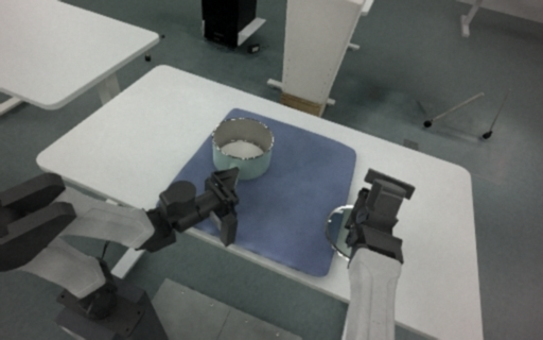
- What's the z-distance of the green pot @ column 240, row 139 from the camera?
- 96.9 centimetres
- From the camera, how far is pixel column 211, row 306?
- 128.6 centimetres
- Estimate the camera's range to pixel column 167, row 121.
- 101.4 centimetres
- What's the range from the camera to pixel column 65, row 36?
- 127.3 centimetres
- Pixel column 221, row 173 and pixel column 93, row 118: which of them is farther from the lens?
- Pixel column 93, row 118
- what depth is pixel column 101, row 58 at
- 120.0 centimetres
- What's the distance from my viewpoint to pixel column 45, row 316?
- 126.4 centimetres
